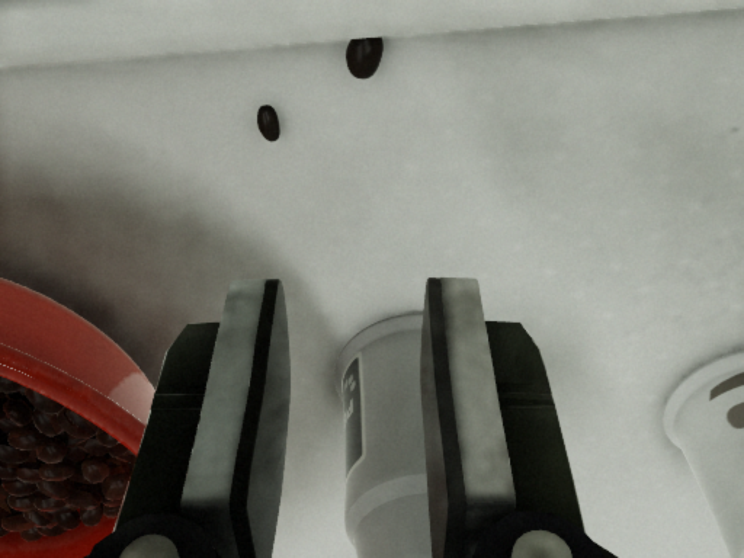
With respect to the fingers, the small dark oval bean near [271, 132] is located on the left.
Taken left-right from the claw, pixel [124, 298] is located 0.062 meters left.
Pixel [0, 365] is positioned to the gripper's left.
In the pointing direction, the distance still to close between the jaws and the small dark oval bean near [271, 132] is 0.072 meters.
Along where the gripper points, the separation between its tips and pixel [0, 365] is 0.021 meters.
